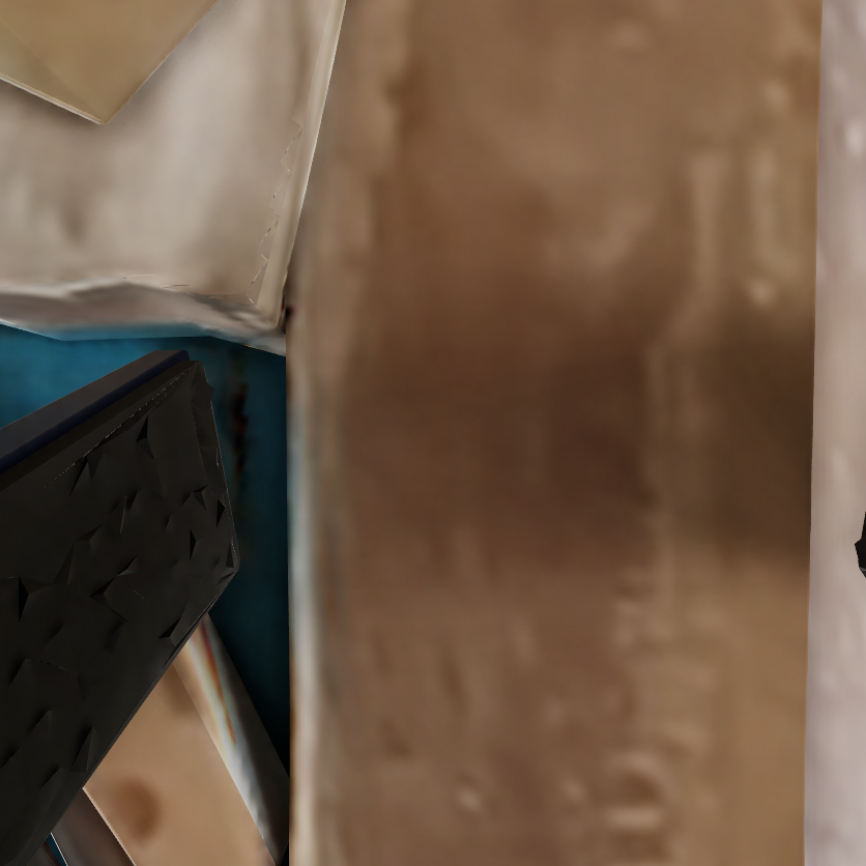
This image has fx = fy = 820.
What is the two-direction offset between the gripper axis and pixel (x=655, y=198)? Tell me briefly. It's 1.2cm to the right and 2.7cm up.
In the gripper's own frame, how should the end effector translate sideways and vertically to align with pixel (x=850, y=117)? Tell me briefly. Go 4.1cm to the right and 3.5cm up.
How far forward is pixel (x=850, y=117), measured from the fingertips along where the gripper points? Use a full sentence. Pixel (x=850, y=117) lies ahead of the gripper tips, along the gripper axis, by 4.2cm.
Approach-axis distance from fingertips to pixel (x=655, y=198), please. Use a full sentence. The along-axis distance from the fingertips to pixel (x=655, y=198) works out to 1.5cm.
